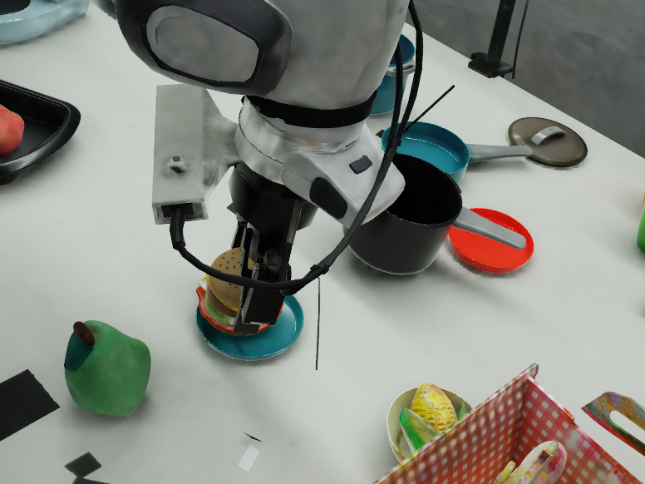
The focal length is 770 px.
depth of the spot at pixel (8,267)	75.8 cm
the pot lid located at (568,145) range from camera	102.9 cm
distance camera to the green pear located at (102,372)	61.0 cm
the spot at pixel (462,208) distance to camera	79.2 cm
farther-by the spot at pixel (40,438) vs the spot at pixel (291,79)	12.6 cm
